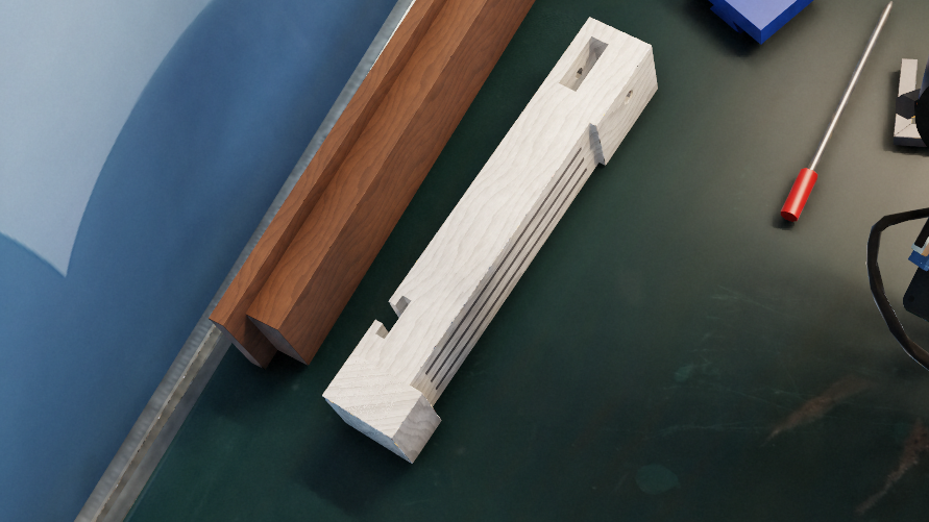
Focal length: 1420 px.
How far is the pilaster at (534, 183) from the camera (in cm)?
71.4
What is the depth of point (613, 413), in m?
0.69
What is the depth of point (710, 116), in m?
0.74
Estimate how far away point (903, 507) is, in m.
0.65
